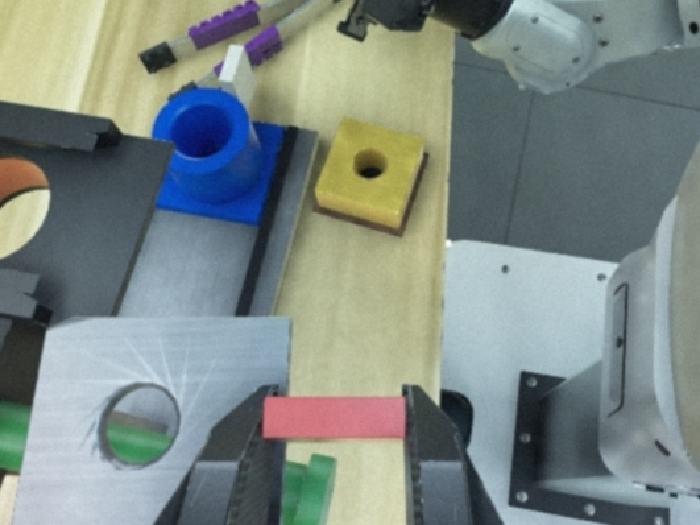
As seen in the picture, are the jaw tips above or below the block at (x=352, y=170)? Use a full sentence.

In the picture, the jaw tips are below the block at (x=352, y=170).

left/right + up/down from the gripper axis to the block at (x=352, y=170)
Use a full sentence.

In the end effector's frame, pointing the fingers straight at the block at (x=352, y=170) calls for a shift of 0.7 cm left and 7.4 cm down.

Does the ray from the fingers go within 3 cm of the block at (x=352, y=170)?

nope

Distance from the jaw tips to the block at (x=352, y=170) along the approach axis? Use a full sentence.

Ignoring sideways offset, the block at (x=352, y=170) is ahead of the fingertips along the gripper's pointing direction by 22.7 cm.

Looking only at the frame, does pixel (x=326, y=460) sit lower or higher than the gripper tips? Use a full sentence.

In the frame, pixel (x=326, y=460) appears lower than the gripper tips.

